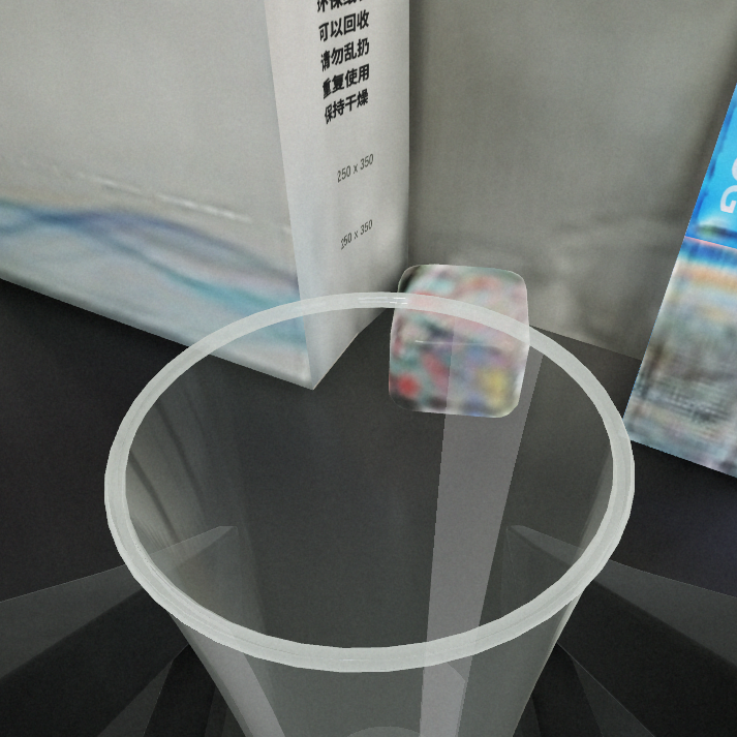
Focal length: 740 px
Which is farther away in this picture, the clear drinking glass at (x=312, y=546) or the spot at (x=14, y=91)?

spot at (x=14, y=91)

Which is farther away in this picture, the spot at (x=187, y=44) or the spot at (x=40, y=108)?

spot at (x=40, y=108)

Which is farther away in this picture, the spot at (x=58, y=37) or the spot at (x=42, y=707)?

spot at (x=58, y=37)

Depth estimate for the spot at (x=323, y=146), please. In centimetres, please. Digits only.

23.8

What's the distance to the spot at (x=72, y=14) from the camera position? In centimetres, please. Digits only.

21.0

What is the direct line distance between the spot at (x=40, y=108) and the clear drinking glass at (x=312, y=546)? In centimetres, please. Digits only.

20.2

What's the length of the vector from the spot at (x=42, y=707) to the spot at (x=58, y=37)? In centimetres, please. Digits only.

21.8

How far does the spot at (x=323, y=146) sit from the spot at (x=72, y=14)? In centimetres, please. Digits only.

8.0

